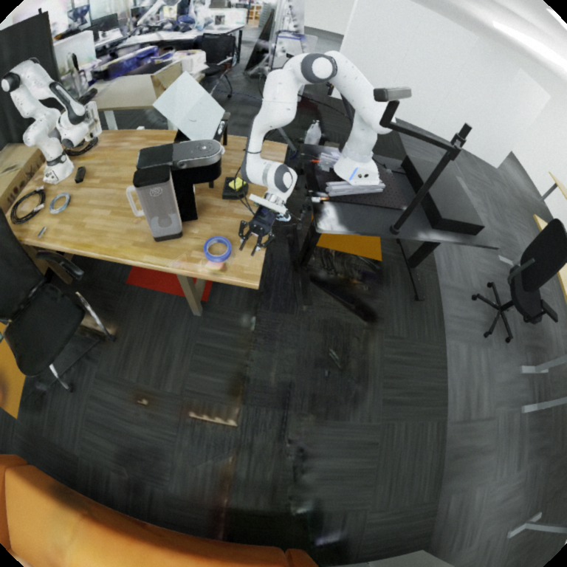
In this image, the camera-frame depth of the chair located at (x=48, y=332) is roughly 923mm.
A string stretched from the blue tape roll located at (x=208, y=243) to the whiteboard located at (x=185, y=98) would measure 636mm.
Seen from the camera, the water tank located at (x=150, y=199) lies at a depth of 750mm.
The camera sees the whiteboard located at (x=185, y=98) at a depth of 860mm.
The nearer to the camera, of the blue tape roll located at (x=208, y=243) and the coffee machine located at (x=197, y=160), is the coffee machine.
